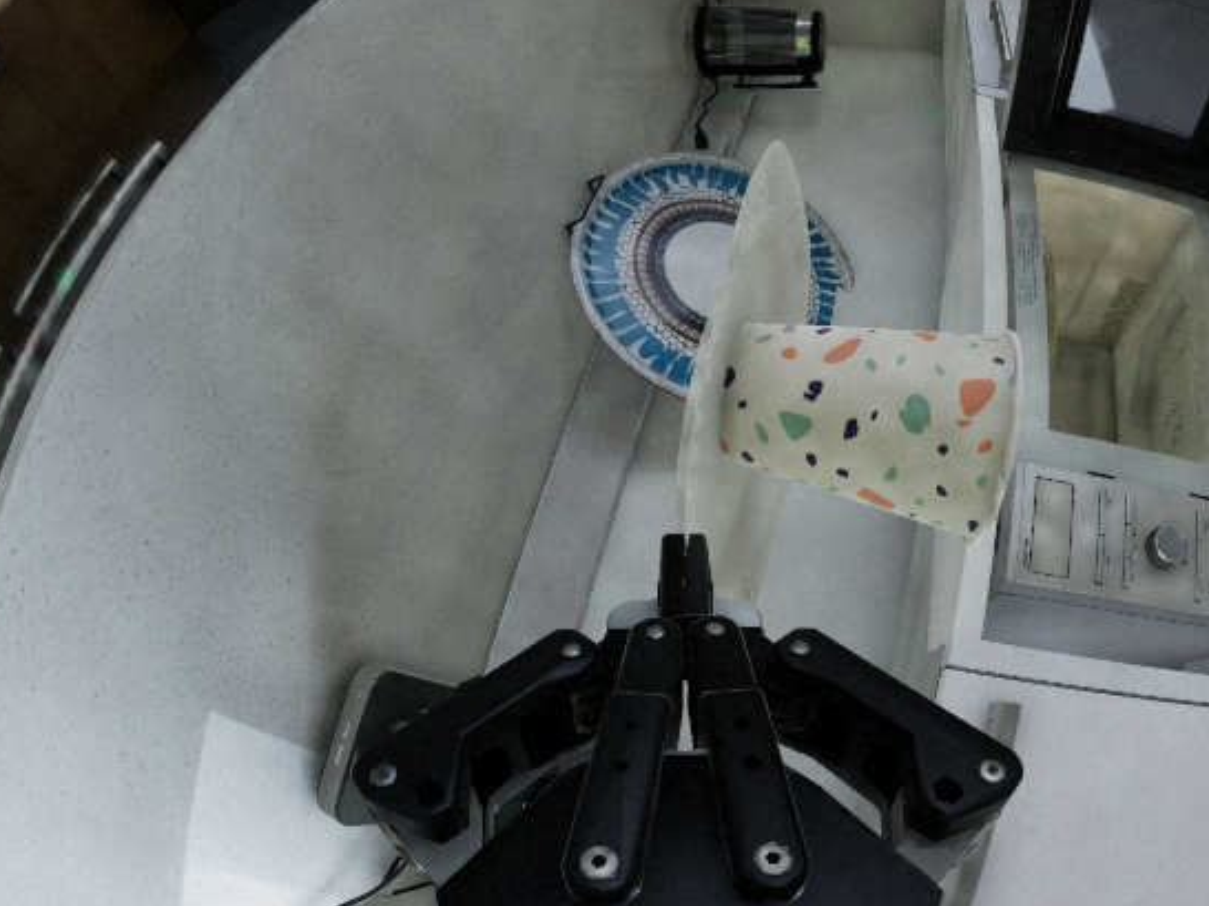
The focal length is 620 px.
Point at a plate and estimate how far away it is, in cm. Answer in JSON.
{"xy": [751, 497], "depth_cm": 32.6}
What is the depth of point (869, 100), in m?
1.051
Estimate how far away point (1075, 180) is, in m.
0.503
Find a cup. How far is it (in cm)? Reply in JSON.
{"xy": [939, 450], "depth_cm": 20.5}
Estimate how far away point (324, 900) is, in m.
0.492
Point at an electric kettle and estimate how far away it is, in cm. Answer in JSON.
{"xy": [771, 32], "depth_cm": 93.7}
